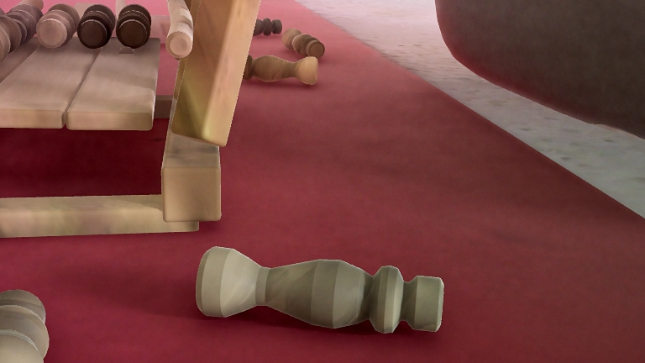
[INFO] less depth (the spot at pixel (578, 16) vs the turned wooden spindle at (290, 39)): the spot at pixel (578, 16)
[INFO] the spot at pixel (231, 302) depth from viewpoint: 24.2 cm
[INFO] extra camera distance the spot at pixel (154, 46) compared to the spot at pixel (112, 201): 17.8 cm
